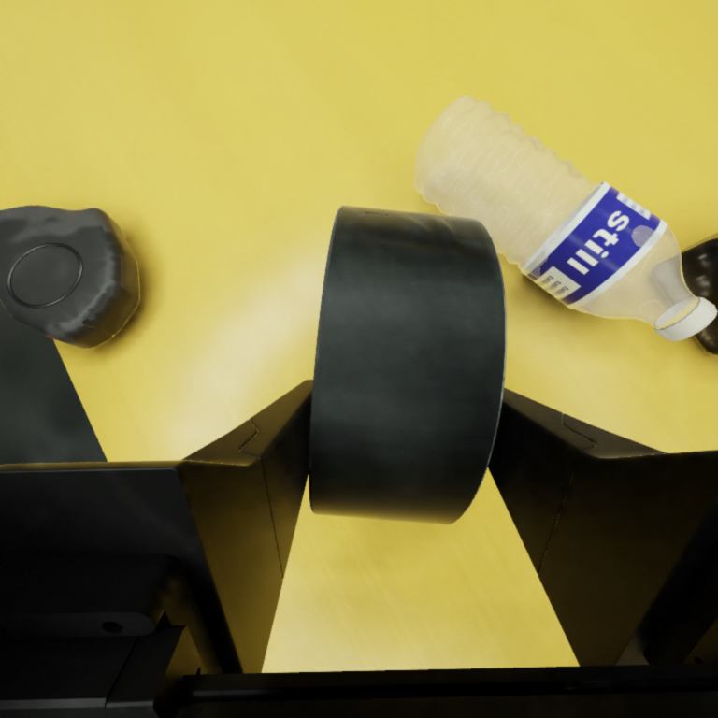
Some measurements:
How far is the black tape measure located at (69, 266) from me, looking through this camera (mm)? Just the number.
201
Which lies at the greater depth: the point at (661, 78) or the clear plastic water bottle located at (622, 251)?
point at (661, 78)
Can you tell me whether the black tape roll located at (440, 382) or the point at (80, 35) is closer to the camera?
black tape roll located at (440, 382)
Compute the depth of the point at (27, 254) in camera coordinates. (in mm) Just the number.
203
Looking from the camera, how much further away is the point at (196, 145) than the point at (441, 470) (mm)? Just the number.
164
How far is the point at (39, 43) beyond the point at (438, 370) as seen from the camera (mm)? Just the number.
190
